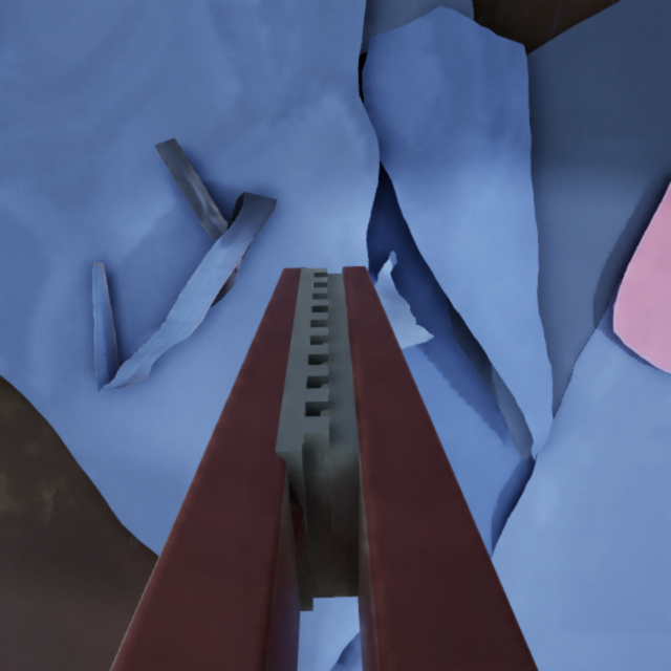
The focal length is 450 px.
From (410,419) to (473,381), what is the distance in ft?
0.74

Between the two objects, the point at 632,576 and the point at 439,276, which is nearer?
the point at 439,276

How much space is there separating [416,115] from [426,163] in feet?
0.07

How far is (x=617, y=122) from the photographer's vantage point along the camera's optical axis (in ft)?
0.69

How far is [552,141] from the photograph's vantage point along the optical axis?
21.6 cm

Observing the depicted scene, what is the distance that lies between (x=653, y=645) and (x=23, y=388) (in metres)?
0.42

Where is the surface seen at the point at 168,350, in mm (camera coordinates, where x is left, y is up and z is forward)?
(95, -9, 253)

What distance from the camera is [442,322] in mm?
244

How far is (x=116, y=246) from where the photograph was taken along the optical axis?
0.781 ft

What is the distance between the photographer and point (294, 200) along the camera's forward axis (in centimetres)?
20.7

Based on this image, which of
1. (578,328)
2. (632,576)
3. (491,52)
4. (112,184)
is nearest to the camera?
(491,52)

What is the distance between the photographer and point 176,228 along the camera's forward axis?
0.757 ft

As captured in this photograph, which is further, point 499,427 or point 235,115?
point 499,427

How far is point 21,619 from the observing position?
1.106ft

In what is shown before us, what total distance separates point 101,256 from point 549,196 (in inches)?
9.32

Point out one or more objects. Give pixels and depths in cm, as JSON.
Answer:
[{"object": "long blue strip", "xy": [254, 212], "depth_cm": 20.2}]

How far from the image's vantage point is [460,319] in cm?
24.2

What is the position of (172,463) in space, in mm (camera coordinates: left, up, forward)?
(102, -80, 279)
